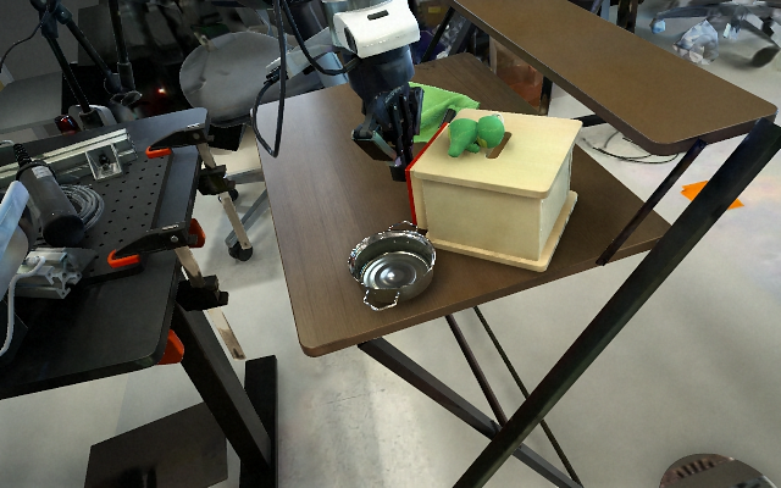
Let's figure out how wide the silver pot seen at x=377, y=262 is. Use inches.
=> 3.8 in
